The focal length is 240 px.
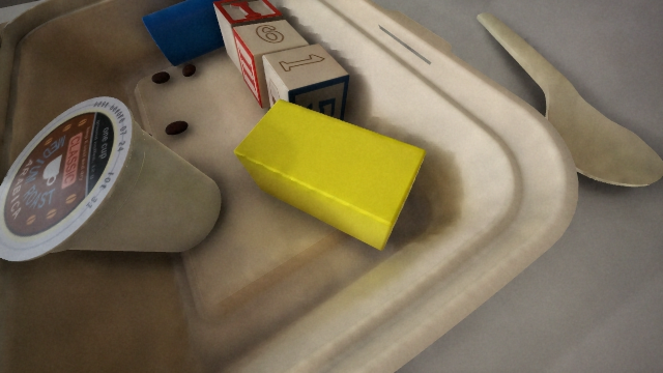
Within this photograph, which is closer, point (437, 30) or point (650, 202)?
point (650, 202)

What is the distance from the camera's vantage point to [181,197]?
0.08m

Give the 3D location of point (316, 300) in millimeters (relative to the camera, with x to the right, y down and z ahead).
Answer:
(-6, 42, 90)

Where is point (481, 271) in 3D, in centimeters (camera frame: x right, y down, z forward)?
(3.2, 1.8, 5.2)

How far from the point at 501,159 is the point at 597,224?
0.229 feet

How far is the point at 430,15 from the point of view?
0.18 m

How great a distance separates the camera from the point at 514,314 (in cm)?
8.6

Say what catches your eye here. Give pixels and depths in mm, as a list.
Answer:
- yellow block [298,151]: 83 mm
- small cup [61,169]: 67 mm
- wooden cube [260,35]: 121 mm
- spoon [584,132]: 117 mm

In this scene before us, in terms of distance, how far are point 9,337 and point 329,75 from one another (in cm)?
12.7

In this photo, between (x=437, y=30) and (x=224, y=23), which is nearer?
(x=224, y=23)

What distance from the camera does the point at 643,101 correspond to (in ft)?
0.42

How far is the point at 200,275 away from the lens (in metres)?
0.10

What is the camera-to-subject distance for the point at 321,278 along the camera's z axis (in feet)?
0.31

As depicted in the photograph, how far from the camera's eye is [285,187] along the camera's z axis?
0.09m

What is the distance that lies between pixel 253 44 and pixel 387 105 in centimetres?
7.1

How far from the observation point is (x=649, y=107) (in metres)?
0.12

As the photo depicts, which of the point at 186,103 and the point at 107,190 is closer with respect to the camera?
the point at 107,190

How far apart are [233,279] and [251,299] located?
1.0 cm
